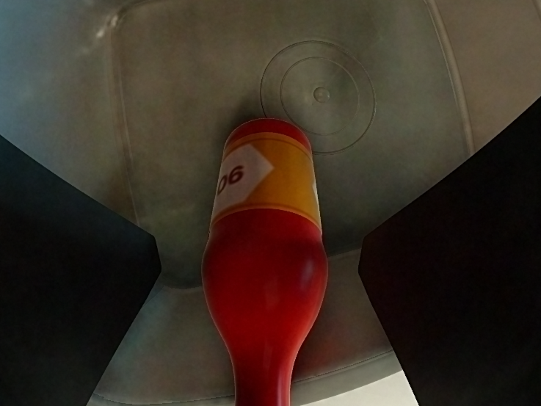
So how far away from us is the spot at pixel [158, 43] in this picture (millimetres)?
Approx. 110 mm.
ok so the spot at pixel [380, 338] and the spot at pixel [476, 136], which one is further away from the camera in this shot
The spot at pixel [476, 136].
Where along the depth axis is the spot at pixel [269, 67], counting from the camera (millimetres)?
Approx. 117 mm.
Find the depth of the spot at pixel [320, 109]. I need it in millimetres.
Approx. 122 mm.
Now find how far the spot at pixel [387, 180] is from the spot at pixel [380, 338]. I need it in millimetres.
Approx. 82 mm.
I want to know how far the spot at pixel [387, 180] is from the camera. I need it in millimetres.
Approx. 130 mm.
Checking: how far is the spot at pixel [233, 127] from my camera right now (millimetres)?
Approx. 119 mm.
